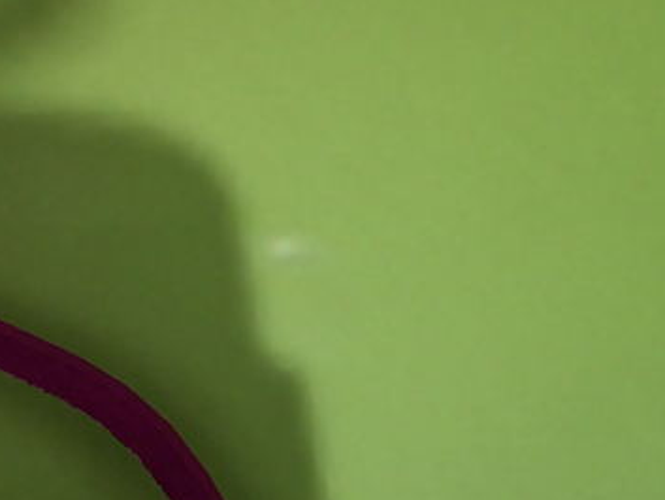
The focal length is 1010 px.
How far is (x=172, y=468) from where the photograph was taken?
3.61 inches

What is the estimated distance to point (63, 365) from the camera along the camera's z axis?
9.2cm

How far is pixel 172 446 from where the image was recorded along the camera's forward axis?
9.2cm

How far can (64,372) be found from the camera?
92 millimetres

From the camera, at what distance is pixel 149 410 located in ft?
0.31

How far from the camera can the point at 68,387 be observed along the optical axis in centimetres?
9.2

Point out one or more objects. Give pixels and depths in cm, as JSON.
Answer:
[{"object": "dark magenta bent strand", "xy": [130, 421], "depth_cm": 9.2}]

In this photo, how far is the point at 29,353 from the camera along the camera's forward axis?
9.2 cm
